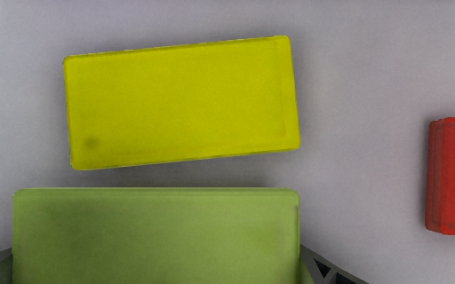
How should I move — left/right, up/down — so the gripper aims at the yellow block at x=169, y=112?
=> 0.0 inches to the right, 0.9 inches up
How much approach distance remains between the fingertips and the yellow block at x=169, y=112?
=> about 1.1 inches
